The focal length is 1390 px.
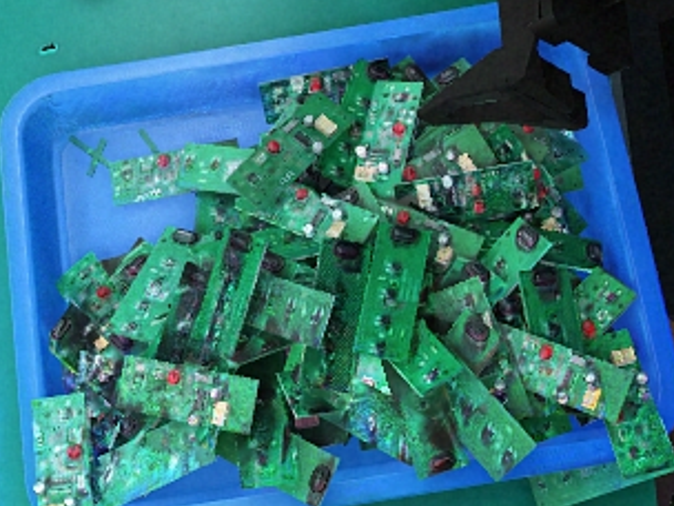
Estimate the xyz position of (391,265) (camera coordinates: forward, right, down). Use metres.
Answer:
(0.697, 0.027, 0.006)

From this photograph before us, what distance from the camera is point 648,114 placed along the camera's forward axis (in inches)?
55.15

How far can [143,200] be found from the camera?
2.553 ft

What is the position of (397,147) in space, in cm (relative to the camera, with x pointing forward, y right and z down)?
(75.1, 3.3, -5.7)

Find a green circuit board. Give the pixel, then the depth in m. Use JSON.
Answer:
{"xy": [302, 134], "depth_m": 0.745}

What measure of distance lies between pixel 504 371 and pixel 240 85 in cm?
22.5

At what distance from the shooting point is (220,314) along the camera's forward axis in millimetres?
678

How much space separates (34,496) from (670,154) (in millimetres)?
801

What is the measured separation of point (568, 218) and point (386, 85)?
4.86 inches

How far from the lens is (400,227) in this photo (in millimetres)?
706

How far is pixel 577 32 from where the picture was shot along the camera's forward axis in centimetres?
62.0

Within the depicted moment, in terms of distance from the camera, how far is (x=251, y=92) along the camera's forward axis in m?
0.790

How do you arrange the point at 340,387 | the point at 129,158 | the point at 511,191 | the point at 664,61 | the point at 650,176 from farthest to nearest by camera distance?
the point at 650,176
the point at 664,61
the point at 129,158
the point at 511,191
the point at 340,387

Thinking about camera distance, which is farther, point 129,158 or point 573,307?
point 129,158

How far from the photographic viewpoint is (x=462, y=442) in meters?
0.681

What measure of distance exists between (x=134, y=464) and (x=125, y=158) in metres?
0.187

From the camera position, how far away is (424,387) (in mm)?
670

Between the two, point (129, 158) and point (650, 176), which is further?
point (650, 176)
